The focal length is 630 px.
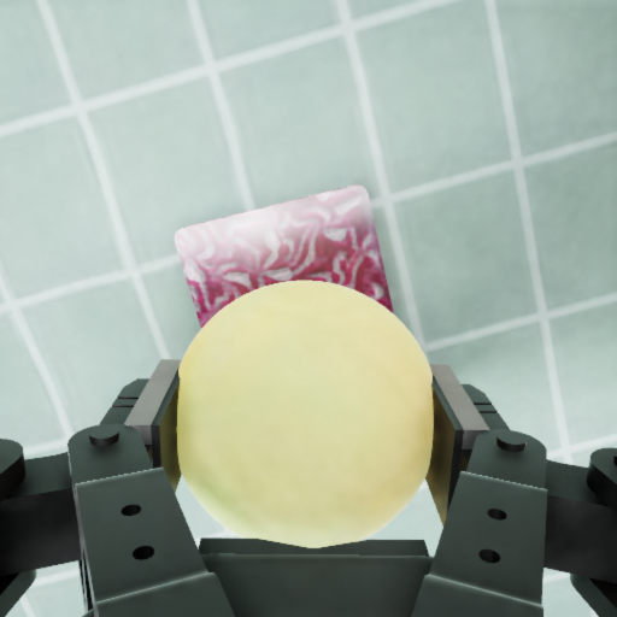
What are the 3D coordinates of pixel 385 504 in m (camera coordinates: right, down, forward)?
(0.016, 0.040, 0.128)

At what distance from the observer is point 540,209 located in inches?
7.22

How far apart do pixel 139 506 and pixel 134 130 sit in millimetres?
123

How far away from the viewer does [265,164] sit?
0.585 ft

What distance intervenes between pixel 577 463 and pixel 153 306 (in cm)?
14.5

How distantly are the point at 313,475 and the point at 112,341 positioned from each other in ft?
0.317

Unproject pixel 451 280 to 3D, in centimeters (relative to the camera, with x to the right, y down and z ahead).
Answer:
(4.3, -0.8, 18.9)

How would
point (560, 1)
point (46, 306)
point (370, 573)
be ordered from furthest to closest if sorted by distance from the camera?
point (46, 306)
point (560, 1)
point (370, 573)

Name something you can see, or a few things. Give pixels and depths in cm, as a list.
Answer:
- yellow ball (336, 425): 12.0 cm

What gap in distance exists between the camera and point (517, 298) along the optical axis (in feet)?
0.626

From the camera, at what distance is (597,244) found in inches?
7.35

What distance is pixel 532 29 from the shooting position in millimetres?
170

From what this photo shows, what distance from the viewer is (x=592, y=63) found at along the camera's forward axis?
0.173 metres

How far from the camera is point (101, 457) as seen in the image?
0.103 m

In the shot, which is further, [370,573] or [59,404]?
[59,404]

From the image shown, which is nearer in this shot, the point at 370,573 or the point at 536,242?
the point at 370,573

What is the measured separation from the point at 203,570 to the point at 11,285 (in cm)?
14.4

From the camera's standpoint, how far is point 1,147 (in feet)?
0.580
